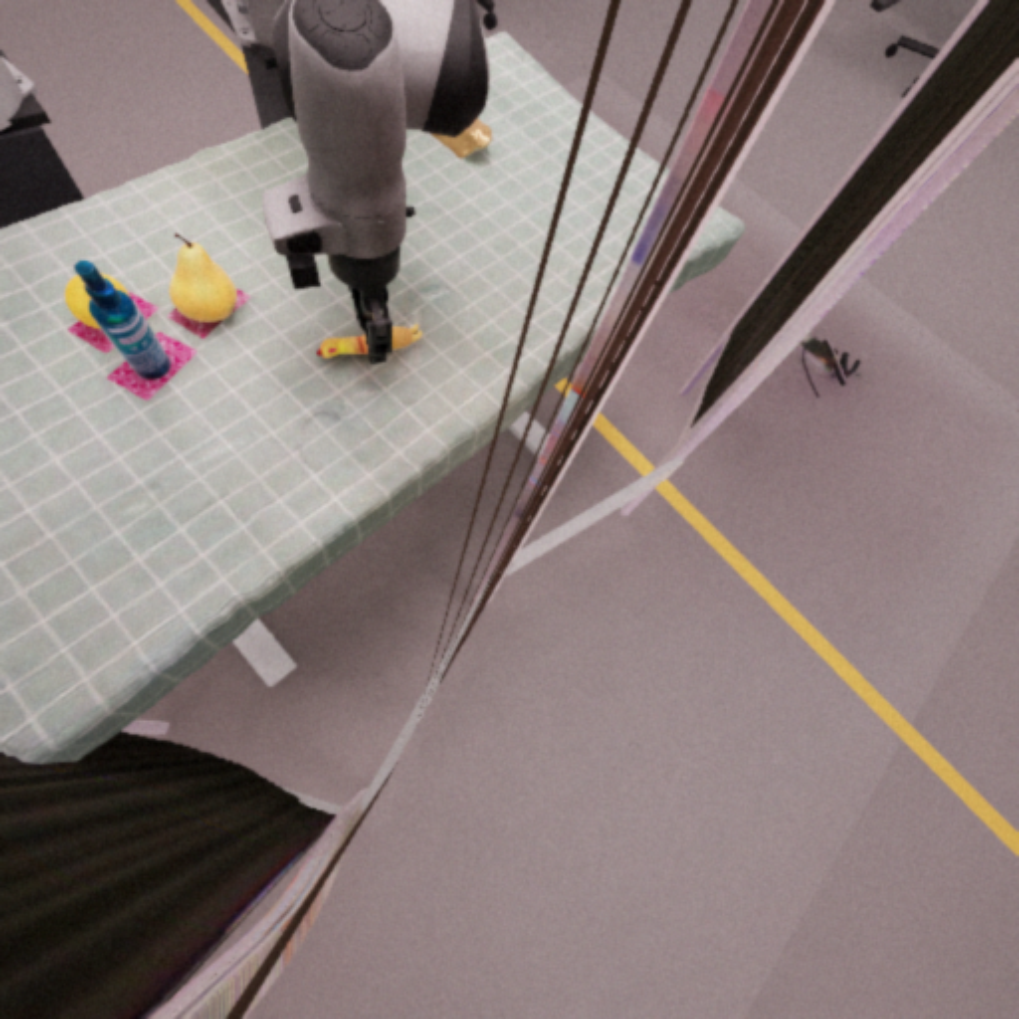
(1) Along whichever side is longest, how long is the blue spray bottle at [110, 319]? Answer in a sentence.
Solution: Measured end to end, the blue spray bottle at [110, 319] is approximately 0.121m.
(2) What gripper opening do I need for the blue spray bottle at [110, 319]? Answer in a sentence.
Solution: A grasp on the blue spray bottle at [110, 319] requires a jaw opening of about 0.041m.
